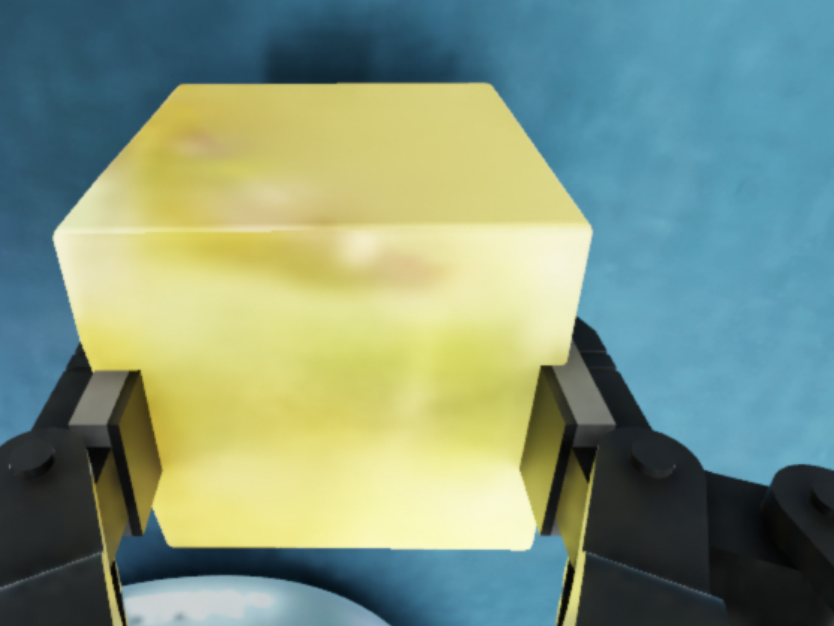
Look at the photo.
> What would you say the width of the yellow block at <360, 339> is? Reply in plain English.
6.9 cm or so.
